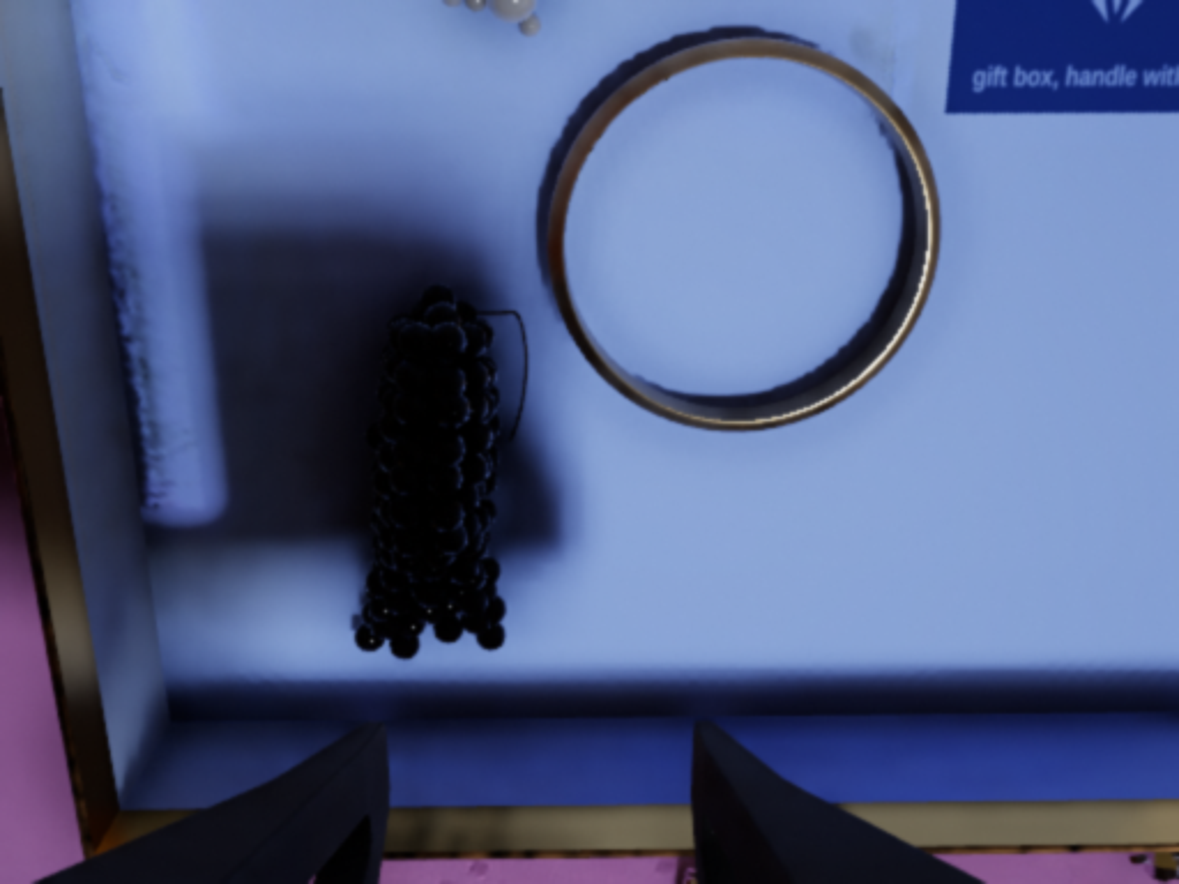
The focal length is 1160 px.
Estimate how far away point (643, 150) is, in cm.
19.4
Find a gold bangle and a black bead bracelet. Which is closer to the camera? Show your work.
Gold bangle: pixel (890, 113), depth ≈ 18.6 cm
Black bead bracelet: pixel (411, 590), depth ≈ 21.5 cm
Comparison: 18.6 < 21.5
Answer: gold bangle
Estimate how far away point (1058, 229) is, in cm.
20.0
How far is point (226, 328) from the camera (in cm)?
20.4
